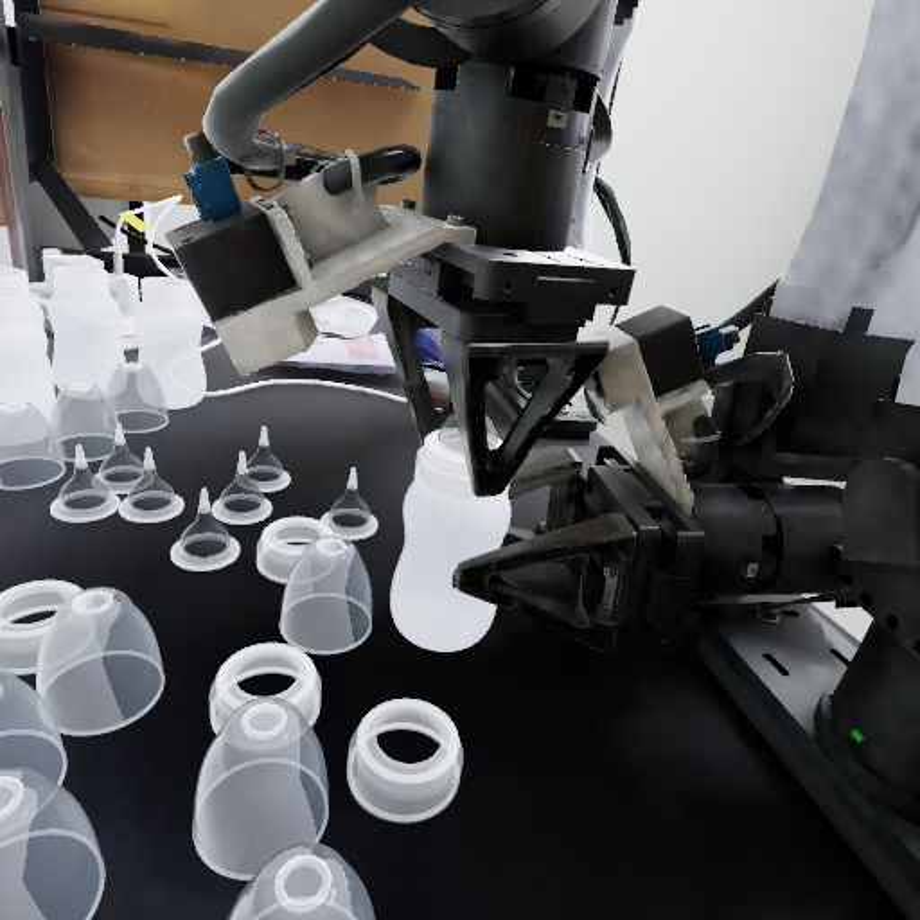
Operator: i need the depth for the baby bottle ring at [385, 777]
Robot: 8.7 inches
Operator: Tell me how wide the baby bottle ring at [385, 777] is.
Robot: 1.7 inches
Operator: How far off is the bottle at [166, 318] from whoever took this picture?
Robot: 19.2 inches
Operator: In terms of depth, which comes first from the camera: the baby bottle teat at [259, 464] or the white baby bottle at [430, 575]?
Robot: the white baby bottle
